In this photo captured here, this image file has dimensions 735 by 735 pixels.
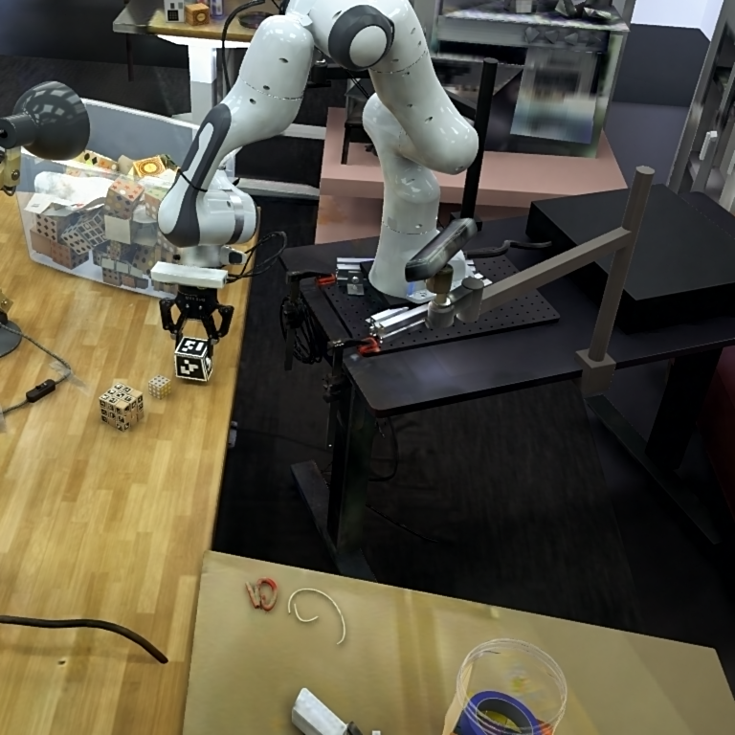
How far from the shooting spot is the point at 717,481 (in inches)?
115.15

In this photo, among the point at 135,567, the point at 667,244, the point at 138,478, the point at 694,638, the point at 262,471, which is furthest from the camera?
the point at 262,471

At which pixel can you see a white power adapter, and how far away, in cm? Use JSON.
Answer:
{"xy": [319, 719], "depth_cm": 131.8}

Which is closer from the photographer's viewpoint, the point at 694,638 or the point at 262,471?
the point at 694,638

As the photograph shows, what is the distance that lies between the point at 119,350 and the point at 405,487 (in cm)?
106.9

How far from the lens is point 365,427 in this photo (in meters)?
2.248

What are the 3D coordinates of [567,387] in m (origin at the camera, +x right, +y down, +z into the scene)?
(0.645, 0.063, 3.229)

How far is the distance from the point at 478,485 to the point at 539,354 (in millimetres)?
869

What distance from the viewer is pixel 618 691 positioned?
1.439 meters

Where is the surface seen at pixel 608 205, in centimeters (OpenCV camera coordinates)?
(57.3, -38.6, 237.8)

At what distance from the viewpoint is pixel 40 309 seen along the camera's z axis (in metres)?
2.089

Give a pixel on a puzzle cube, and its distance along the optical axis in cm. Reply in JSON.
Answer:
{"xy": [125, 411], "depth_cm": 178.4}

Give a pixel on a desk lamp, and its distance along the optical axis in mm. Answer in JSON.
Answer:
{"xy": [46, 112], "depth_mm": 1871}

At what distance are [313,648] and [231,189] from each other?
815 millimetres

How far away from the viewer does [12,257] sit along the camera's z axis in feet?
7.342

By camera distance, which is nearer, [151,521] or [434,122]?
[151,521]

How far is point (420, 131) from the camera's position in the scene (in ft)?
5.925

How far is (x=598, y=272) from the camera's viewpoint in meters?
2.159

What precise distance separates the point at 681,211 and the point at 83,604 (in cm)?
163.6

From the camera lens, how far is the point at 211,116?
164.0cm
